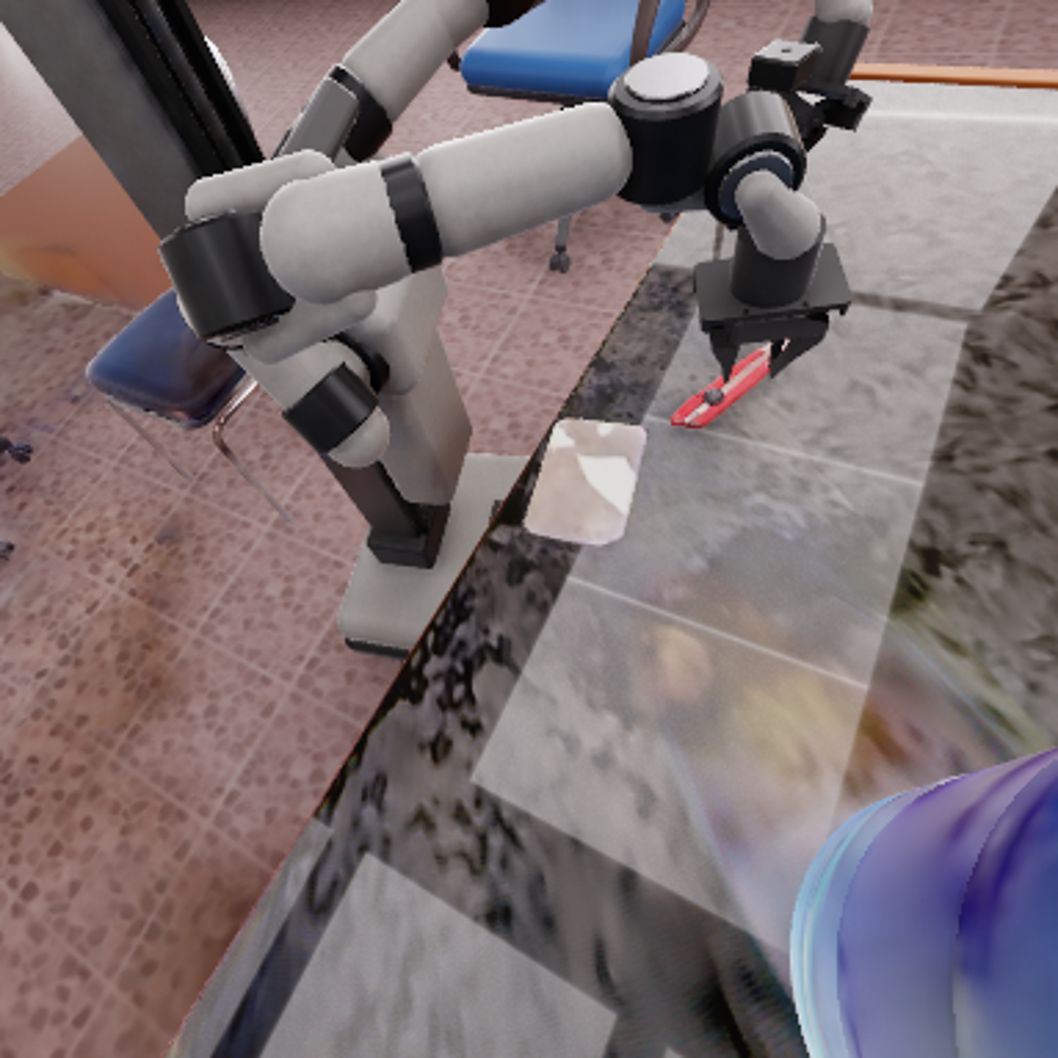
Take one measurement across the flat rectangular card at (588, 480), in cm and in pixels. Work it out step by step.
Actual span ≈ 10.2 cm
Endpoints: (541, 469), (635, 491)
Apparent span = sqrt((635 - 541)^2 + (491 - 469)^2) = 97 px
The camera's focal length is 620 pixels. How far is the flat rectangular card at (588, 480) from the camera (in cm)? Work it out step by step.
Depth = focal length * actual span / apparent span = 620 * 10.2 / 97 = 65.2 cm
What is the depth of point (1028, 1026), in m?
0.168
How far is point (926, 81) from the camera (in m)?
0.825
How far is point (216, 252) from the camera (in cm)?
37.6
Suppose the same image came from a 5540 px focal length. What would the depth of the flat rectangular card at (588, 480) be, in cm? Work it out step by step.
Depth = focal length * actual span / apparent span = 5540 * 10.2 / 97 = 582.6 cm
